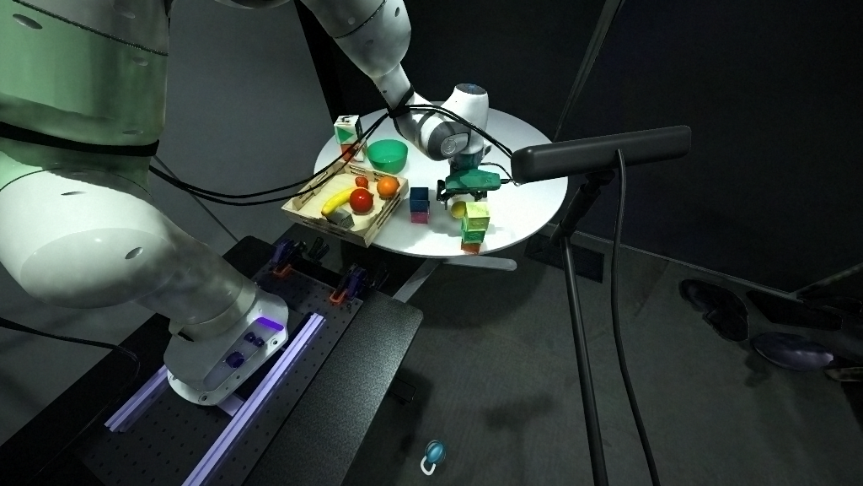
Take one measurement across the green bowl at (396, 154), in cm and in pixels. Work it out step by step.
Actual span ≈ 15.9 cm
Opposite edges: (366, 149), (406, 160)
Span in the image = √((406 − 366)² + (160 − 149)²) = 41 px
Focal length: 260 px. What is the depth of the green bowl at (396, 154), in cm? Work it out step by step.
Distance from the camera = focal length × actual span ÷ span in the image = 260 × 15.9 ÷ 41 = 100.8 cm
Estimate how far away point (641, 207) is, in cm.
146.6
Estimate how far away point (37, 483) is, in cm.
43.7
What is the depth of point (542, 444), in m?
1.06
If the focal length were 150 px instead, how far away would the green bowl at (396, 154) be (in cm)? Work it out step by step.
Distance from the camera = focal length × actual span ÷ span in the image = 150 × 15.9 ÷ 41 = 58.2 cm
